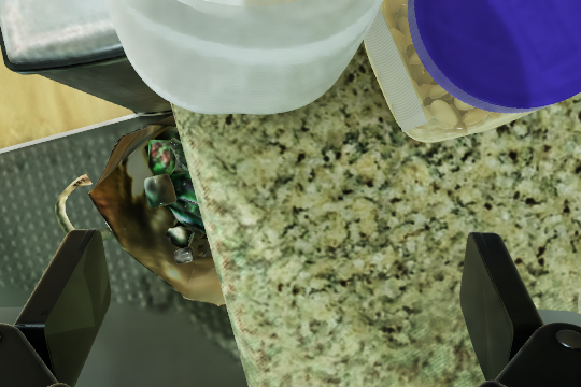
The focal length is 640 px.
Give the along-axis distance from the fingertip plane to the spot at pixel 195,42. Roughly is fine. Reply in plain English.
5 inches in the pointing direction.
Give me the fingertip distance to the spot at pixel 274,141. Roughly is fine. Reply in plain English.
roughly 13 inches
What depth would a depth sensor at the camera report for the spot at pixel 370,197? Roughly is fine. Reply in plain English.
20 inches from the camera.
